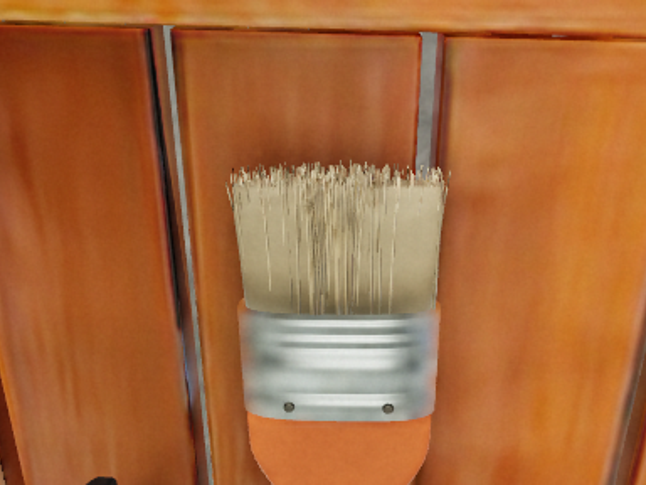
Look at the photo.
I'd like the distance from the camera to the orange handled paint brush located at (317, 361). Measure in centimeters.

Approximately 12.3 cm.

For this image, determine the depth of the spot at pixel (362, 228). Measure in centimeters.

Approximately 11.3 cm.

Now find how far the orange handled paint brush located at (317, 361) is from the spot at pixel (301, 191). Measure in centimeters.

Approximately 3.1 cm.

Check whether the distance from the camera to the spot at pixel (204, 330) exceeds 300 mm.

No.

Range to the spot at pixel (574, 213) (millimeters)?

Approximately 122 mm.

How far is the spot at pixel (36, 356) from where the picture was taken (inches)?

Approximately 5.5 in.

